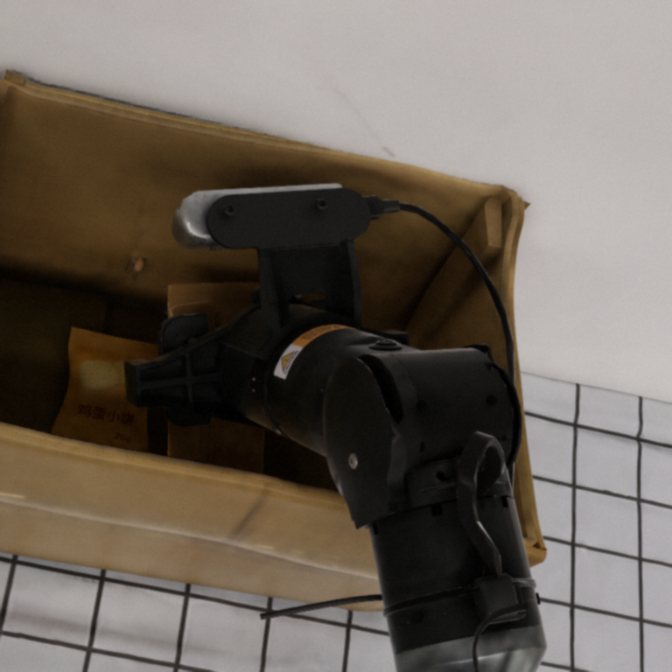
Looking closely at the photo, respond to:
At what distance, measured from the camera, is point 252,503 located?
0.587 meters

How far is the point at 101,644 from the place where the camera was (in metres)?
0.705

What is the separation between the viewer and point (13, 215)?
71.4 centimetres

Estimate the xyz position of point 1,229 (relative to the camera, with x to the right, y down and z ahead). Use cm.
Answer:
(-18.2, -5.8, 72.7)

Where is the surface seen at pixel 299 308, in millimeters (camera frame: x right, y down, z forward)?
(-17, -13, 618)

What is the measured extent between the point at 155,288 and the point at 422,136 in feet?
0.675

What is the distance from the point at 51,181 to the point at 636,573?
0.434m

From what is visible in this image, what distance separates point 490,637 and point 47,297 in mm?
394

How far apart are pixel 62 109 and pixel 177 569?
0.246m

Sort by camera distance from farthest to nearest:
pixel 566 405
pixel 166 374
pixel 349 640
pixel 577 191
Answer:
1. pixel 566 405
2. pixel 349 640
3. pixel 577 191
4. pixel 166 374

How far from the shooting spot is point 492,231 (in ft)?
2.228

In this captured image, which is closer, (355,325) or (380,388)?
(380,388)

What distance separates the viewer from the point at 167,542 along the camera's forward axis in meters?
0.661

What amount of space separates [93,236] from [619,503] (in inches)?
14.84

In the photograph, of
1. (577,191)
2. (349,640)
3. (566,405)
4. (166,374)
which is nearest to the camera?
(166,374)

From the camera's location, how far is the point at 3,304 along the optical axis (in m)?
0.761

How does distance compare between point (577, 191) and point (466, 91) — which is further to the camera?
point (577, 191)

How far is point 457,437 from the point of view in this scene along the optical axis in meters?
0.497

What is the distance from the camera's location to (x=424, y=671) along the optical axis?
1.561ft

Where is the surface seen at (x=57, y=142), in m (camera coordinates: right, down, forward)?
(-0.137, -0.095, 0.654)

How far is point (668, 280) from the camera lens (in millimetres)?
757

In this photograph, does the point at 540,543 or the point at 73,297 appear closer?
the point at 540,543

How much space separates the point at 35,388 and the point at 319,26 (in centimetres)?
28.1
